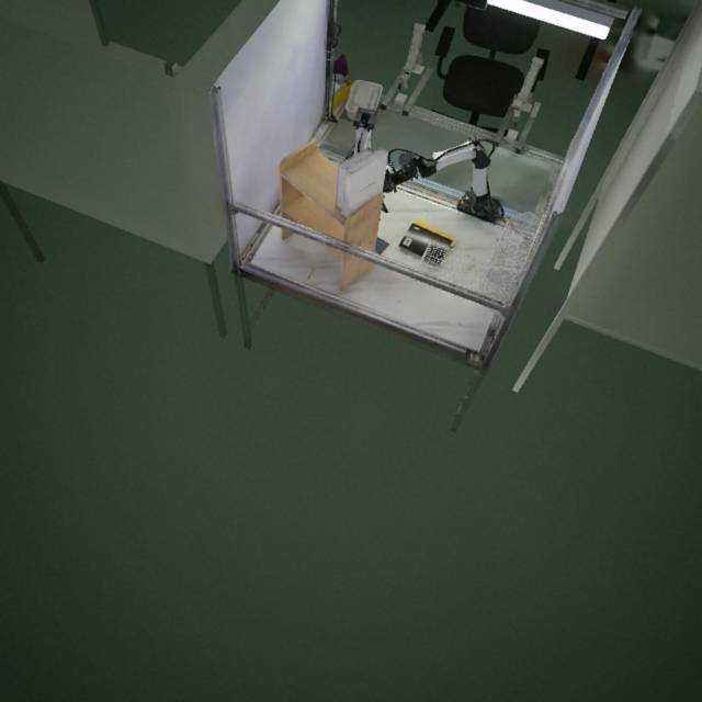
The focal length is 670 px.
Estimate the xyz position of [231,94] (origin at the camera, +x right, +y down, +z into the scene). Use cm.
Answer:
(-42.0, -90.5, 236.1)

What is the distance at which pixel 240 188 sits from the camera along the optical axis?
8.997ft

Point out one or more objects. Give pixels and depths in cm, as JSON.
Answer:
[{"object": "white mesh basket", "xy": [508, 287], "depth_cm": 266.3}, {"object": "white book", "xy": [371, 171], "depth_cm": 246.5}]

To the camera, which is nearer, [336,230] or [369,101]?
[336,230]

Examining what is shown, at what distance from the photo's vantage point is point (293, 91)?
2886 millimetres

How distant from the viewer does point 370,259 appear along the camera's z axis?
258.5 centimetres

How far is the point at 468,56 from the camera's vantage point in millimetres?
4259

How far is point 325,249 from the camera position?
3.062 metres

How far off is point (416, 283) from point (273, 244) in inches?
26.61

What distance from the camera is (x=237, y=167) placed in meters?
2.640

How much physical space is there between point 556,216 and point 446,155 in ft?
3.009

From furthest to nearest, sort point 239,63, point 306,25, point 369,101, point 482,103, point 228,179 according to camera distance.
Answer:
point 482,103 → point 369,101 → point 306,25 → point 228,179 → point 239,63

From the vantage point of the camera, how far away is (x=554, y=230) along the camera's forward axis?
2.067 metres

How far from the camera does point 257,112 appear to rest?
8.577ft

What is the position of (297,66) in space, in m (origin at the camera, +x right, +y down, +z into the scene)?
(-0.226, -1.210, 2.841)

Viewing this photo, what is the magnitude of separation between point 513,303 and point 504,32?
7.993 ft

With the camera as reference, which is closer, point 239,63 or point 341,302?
point 239,63
